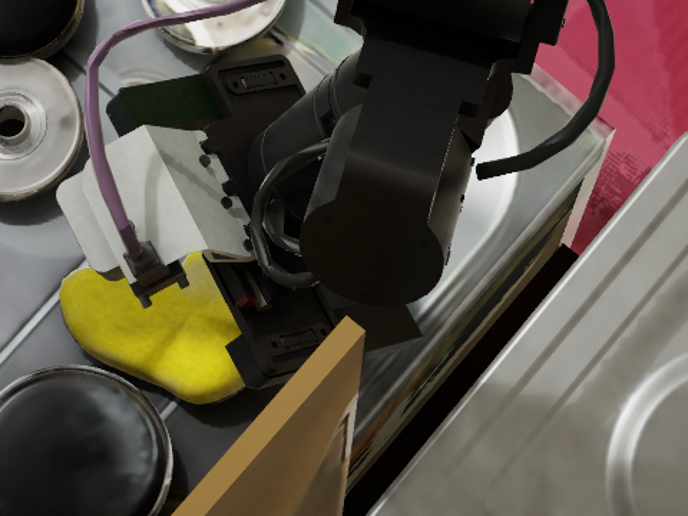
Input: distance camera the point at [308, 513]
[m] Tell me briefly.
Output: That's 1.35 metres.
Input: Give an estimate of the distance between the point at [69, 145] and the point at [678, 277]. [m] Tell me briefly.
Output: Roughly 0.29 metres in a straight line.
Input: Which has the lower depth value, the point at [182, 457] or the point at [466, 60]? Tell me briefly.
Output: Pretty sure it's the point at [466, 60].
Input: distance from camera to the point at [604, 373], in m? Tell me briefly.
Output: Somewhere near 1.49 metres.
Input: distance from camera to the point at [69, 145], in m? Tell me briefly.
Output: Depth: 1.50 metres.
